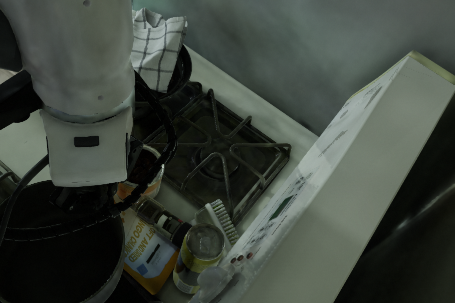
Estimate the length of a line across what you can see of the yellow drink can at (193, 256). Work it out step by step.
Physical size ≈ 5.6 cm
Edge pixels: (179, 252), (217, 264)
Apparent size = √((217 − 179)² + (264 − 252)²) = 40 px
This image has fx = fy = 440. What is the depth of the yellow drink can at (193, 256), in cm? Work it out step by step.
Depth = focal length × physical size / apparent size = 440 × 5.6 / 40 = 61.6 cm
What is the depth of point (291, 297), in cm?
43.4
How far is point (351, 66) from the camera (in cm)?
79.0
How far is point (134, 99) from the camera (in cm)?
41.1
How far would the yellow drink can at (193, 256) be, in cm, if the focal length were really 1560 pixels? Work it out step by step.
Depth = focal length × physical size / apparent size = 1560 × 5.6 / 40 = 218.4 cm
